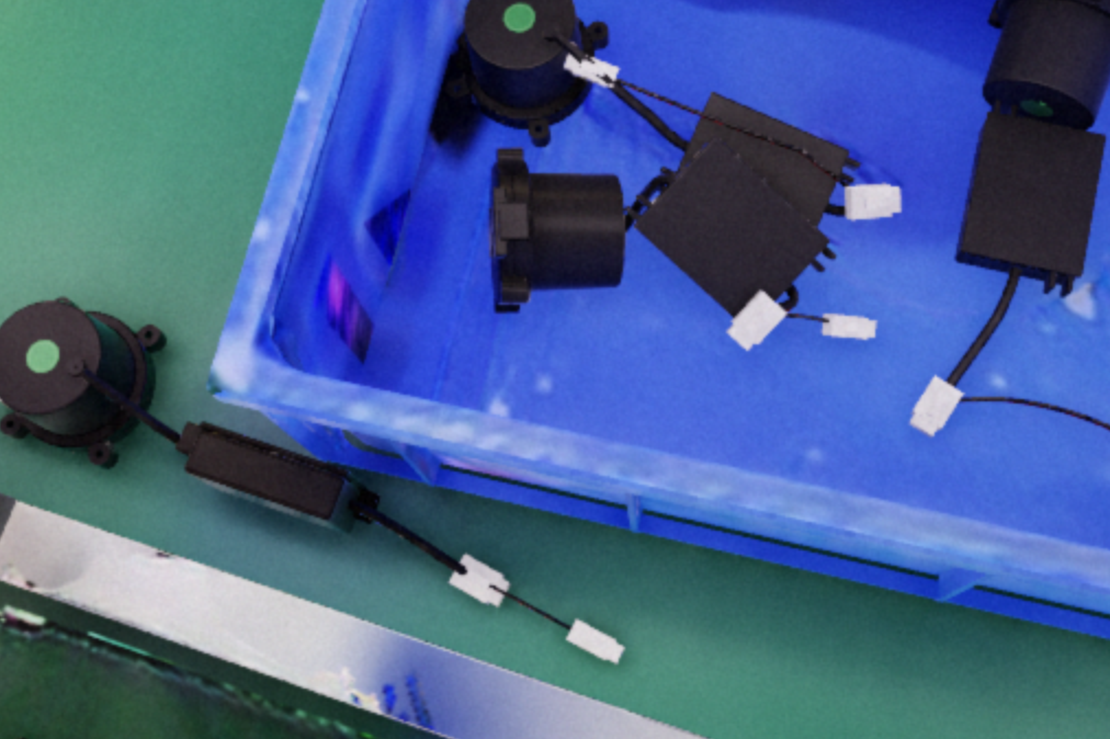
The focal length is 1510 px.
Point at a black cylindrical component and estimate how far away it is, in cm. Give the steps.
Position in the image: (538, 44)
Edge pixels: (462, 21), (868, 219)
Apparent size = √((868 − 462)² + (219 − 21)²) = 452 px
True size ≈ 21.7 cm
Depth = focal length × true size ÷ apparent size = 1510 × 21.7 ÷ 452 = 72.5 cm
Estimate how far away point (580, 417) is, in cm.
73.2
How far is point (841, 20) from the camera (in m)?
0.79
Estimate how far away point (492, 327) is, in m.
0.75
